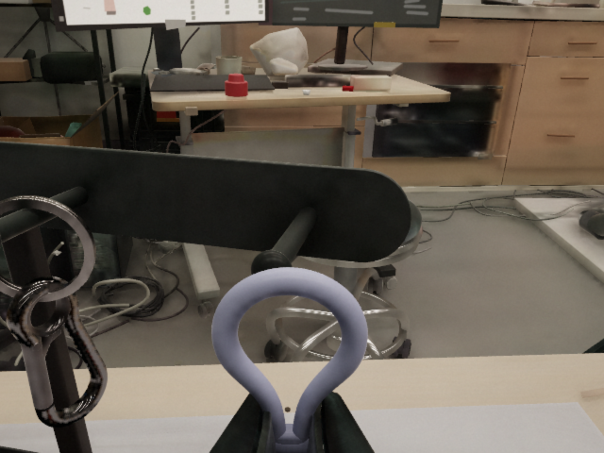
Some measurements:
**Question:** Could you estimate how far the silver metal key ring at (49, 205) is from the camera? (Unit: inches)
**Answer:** 4.9 inches

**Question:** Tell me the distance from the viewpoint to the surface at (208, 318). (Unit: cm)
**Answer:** 151.1 centimeters

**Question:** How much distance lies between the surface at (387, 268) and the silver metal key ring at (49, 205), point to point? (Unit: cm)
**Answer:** 157.7 centimeters

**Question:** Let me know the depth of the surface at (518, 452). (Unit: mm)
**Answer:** 298 millimeters

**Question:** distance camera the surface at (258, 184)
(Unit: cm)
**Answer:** 13.6 centimeters

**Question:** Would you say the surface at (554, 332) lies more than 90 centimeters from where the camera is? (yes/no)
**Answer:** yes

